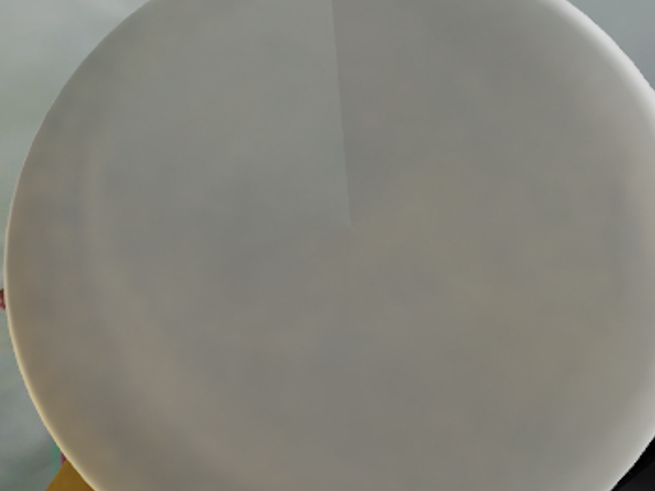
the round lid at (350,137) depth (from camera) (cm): 12.9
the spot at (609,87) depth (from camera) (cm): 13.0
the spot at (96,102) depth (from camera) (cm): 13.0
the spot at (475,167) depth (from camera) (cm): 12.7
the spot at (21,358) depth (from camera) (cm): 12.4
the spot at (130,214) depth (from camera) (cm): 12.6
